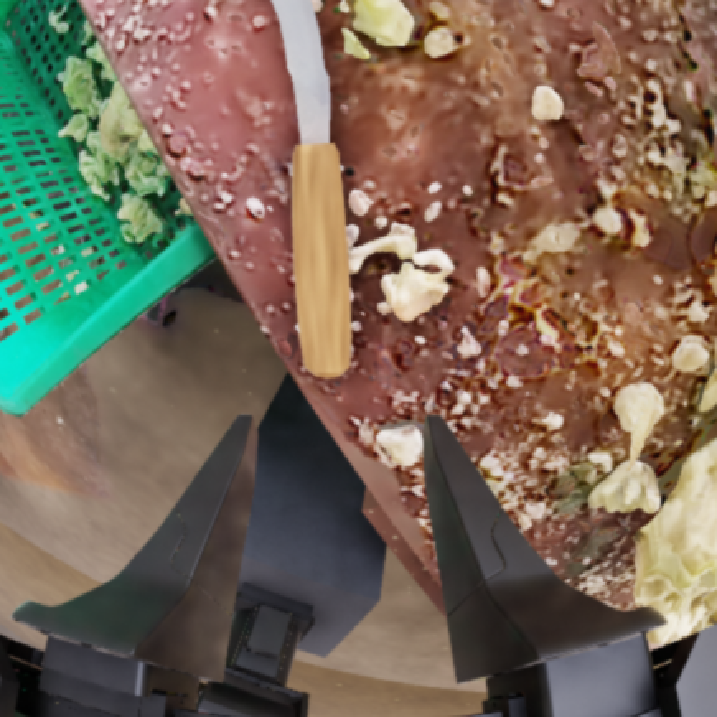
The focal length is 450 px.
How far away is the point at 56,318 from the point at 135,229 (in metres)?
0.155

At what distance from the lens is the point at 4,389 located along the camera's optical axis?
0.290m

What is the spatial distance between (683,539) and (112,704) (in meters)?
0.225

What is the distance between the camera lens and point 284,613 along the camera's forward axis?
30.2 cm

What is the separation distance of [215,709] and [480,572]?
24.7 centimetres

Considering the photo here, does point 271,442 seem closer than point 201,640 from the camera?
No

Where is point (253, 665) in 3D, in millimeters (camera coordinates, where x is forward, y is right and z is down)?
(263, -72, 220)

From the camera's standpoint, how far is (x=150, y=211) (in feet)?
1.541

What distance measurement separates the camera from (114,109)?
36.1cm

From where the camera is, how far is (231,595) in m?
0.103

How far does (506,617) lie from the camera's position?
6.8cm

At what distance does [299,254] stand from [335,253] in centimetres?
1.5

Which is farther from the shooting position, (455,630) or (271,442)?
(271,442)

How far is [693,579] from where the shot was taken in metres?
0.150

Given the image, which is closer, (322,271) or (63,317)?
(322,271)

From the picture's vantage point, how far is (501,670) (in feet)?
0.226

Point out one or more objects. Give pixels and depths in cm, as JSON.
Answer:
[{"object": "curved steel knife", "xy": [327, 239], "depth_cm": 16.5}, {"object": "green plastic basket", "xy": [38, 358], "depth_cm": 33.6}]

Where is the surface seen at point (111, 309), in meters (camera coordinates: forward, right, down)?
(0.228, -0.141, -0.026)
